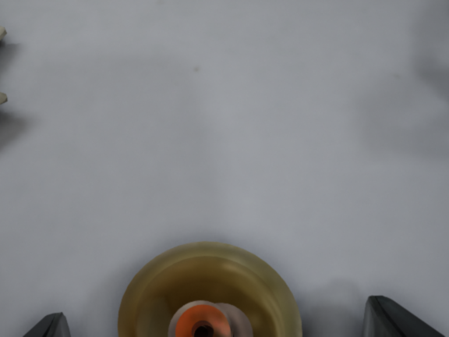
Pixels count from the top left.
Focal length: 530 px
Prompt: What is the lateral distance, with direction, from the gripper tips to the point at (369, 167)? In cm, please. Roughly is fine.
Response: 4 cm to the right, more or less.

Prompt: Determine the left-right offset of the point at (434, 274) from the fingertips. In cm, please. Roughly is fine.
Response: 5 cm to the right, more or less.

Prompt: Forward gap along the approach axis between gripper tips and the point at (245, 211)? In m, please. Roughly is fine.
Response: Roughly 0.03 m ahead of the tips.

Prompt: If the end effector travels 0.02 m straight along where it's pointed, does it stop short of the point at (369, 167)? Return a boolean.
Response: True

